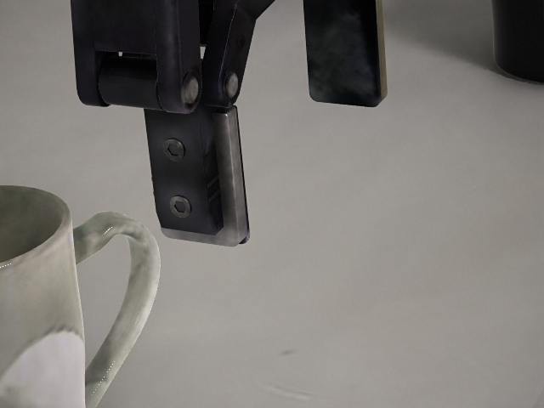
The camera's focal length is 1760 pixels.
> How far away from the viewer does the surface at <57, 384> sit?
about 602 millimetres
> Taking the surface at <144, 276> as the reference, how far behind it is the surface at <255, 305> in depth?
about 104 millimetres
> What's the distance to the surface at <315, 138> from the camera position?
about 906 millimetres
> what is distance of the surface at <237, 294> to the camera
about 759 millimetres
